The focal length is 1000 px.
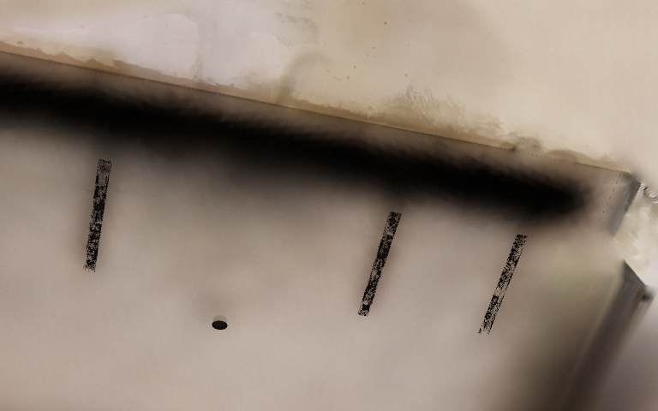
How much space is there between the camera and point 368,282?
244.9 centimetres

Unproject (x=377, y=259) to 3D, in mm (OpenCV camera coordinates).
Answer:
(117, 132, 2416)

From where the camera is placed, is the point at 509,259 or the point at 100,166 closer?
the point at 100,166

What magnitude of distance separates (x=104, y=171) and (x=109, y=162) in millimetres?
28

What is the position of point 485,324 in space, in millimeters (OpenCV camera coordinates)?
(398, 302, 2537)

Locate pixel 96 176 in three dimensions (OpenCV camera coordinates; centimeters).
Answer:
(-52.6, -6.5, 225.3)

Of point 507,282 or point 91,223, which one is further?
point 507,282

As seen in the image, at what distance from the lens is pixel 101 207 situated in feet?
7.528

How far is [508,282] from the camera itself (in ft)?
8.120

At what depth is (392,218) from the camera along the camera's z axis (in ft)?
7.736

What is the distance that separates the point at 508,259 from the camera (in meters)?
2.438

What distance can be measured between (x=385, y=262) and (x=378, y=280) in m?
0.055

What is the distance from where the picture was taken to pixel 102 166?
2240 millimetres

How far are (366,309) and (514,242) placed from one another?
0.402 m

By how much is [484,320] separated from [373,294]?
0.299 m

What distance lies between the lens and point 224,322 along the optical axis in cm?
246.6

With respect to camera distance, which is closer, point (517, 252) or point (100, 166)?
point (100, 166)

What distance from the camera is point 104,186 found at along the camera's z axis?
7.436ft

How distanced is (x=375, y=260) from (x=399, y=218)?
0.129m

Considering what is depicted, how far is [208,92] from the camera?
2.162m

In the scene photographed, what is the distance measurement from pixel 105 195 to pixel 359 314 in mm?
693
